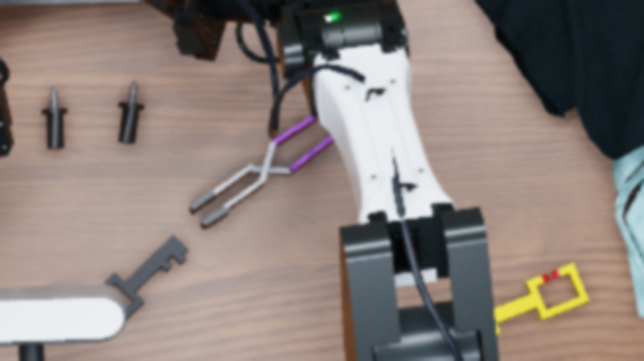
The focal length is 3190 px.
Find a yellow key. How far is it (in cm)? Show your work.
Location: (512, 306)
Edges: (528, 280), (544, 319)
Apparent span = sqrt((544 - 528)**2 + (319 - 280)**2) = 42 px
Real span ~ 3.2 cm
Depth = focal length * real span / apparent span = 3190 * 3.2 / 42 = 243.0 cm
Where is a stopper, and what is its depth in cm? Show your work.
Location: (54, 137)
Edges: (54, 87), (54, 149)
Apparent span = 149 - 87 = 62 px
Real span ~ 4.9 cm
Depth = focal length * real span / apparent span = 3190 * 4.9 / 62 = 252.1 cm
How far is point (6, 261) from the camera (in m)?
2.42
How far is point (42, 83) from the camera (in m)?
2.46
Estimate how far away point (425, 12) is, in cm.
251.2
